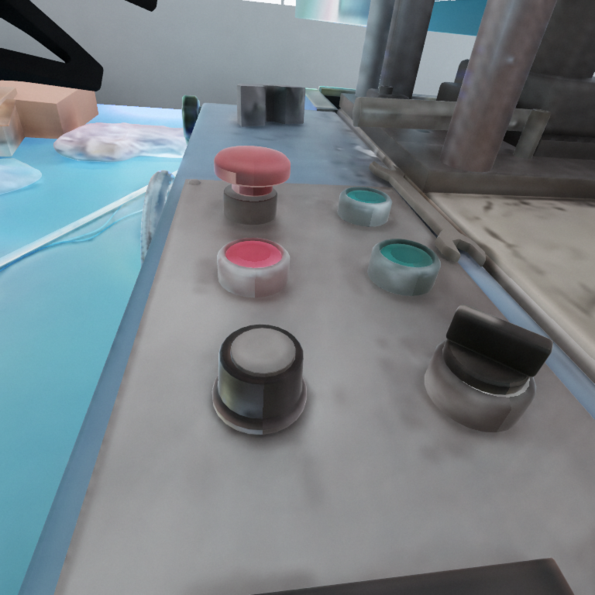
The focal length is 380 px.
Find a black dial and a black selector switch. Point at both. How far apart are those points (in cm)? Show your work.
Black dial: at (258, 400), depth: about 9.6 cm
Black selector switch: at (501, 345), depth: about 10.5 cm
Difference in the image plane: about 6.7 cm
Depth difference = 10.5 - 9.6 = 0.9 cm
Distance = sqrt(difference in the image plane^2 + depth difference^2) = sqrt(6.7^2 + 0.9^2) = 6.8 cm
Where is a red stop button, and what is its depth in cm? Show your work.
Pixel: (240, 167)
Edges: (213, 171), (290, 171)
Apparent size = 290 - 213 = 77 px
Physical size: about 3.9 cm
Distance from the camera = focal length * physical size / apparent size = 380 * 3.9 / 77 = 19.2 cm
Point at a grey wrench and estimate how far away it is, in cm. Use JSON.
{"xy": [448, 235], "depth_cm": 20.1}
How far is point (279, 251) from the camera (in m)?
0.161
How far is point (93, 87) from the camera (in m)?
0.190
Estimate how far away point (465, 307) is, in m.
0.110
